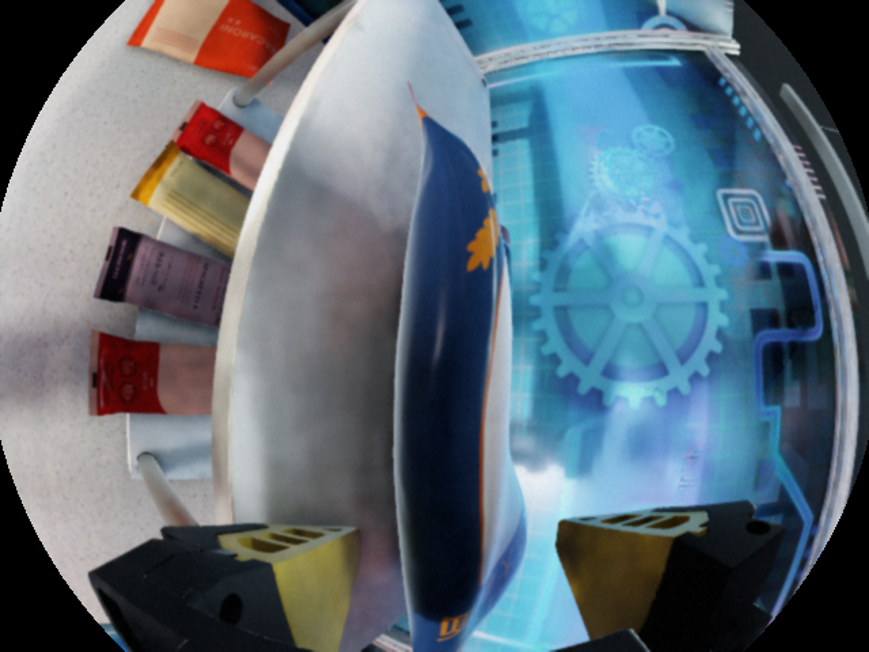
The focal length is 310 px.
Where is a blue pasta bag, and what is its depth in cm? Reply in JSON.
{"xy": [460, 567], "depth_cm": 7.1}
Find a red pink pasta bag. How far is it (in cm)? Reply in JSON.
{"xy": [167, 376], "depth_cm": 22.1}
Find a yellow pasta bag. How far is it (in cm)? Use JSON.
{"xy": [169, 186], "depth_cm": 21.5}
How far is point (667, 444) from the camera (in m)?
0.28
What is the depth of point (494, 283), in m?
0.07
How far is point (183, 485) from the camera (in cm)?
27.6
